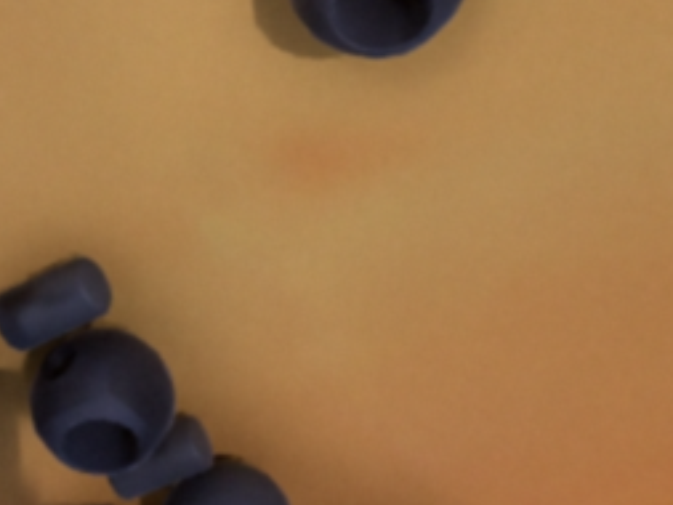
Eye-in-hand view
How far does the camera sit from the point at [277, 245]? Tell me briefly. Around 19.5 cm.
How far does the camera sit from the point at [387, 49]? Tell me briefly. Around 15.7 cm.
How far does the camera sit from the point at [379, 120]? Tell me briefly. Around 18.3 cm.
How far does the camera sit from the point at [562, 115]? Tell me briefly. Around 18.4 cm.
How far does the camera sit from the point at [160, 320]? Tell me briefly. Around 20.2 cm.
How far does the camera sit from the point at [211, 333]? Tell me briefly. Around 20.4 cm.
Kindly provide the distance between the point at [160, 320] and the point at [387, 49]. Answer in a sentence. I'd say 6.0 cm.
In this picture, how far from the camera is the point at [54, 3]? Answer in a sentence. It's about 17.0 cm away.
